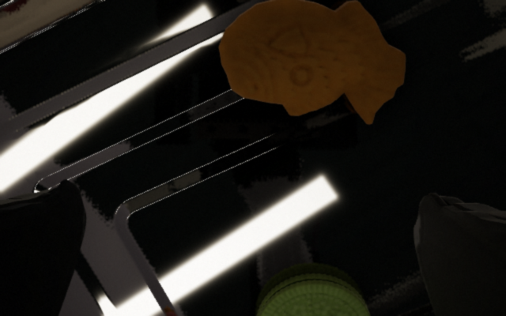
the fish shaped cookie at pixel (340,51) distance from fingertips (millimeters) ... 66
tool tip to the point at (228,297) along axis (millimeters) ... 33
L/R of the point at (108,60) w.r.t. gripper ... left
fingertip-to-point at (228,297) lateral offset (millimeters) ... left by 8
approach-axis distance from the gripper tips to the point at (108,60) (millimeters) ... 75
tool tip to the point at (6,124) (millimeters) ... 114
